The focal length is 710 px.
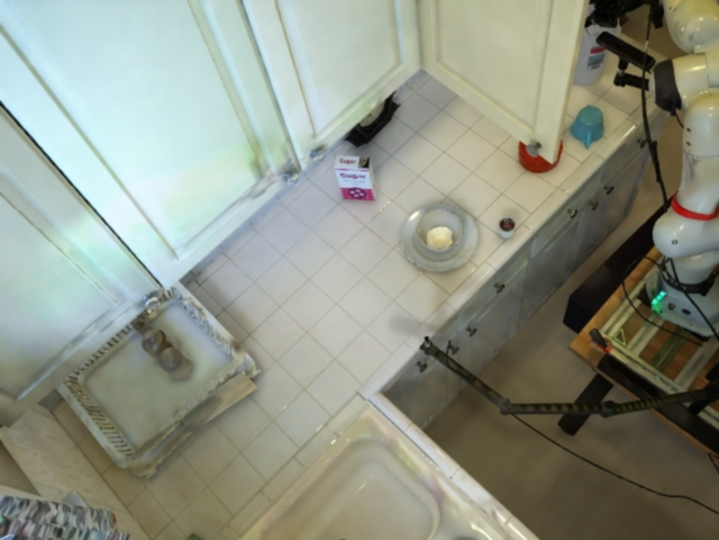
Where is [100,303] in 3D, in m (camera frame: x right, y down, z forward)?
(-0.485, 0.062, 1.325)

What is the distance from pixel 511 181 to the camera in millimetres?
2030

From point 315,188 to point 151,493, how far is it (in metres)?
0.952

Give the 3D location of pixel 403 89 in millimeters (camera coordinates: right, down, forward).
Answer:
(140, -568, 2227)

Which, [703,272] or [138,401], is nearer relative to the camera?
[703,272]

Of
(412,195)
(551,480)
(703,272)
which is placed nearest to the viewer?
(703,272)

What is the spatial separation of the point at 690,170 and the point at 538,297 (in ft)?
3.628

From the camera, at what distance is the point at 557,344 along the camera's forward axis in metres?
2.757

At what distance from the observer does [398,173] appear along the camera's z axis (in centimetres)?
209.2

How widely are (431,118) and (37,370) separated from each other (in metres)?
1.349

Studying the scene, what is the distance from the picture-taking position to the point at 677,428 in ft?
5.841

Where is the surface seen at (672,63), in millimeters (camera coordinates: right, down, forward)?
(665, -438, 1503)

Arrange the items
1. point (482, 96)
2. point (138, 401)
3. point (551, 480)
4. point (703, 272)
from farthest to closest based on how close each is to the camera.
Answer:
1. point (551, 480)
2. point (138, 401)
3. point (703, 272)
4. point (482, 96)

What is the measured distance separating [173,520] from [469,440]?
1.255 metres

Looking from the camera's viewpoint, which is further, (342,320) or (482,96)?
(342,320)

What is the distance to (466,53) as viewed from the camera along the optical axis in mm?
1438

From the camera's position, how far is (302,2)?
3.996 ft

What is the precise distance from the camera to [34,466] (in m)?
1.427

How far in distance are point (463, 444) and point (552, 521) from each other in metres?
0.400

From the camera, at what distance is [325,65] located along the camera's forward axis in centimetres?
136.9

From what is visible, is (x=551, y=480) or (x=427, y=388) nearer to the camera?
(x=427, y=388)

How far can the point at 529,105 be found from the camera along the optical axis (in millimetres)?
1393

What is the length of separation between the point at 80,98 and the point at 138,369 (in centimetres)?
100.8
